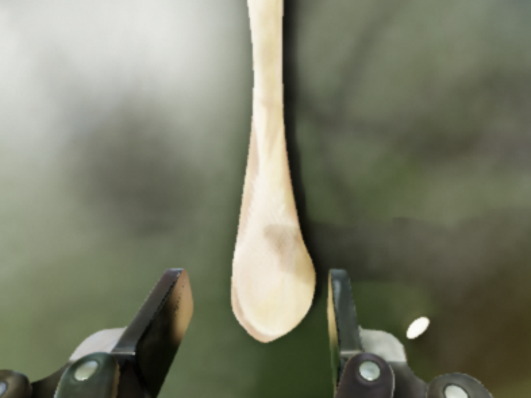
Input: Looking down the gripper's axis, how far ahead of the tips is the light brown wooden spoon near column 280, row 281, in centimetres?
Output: It's 4.8 centimetres.
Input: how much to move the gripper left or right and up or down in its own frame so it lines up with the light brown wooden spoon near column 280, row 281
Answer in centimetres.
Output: Move 0.4 centimetres to the right and 3.9 centimetres down.
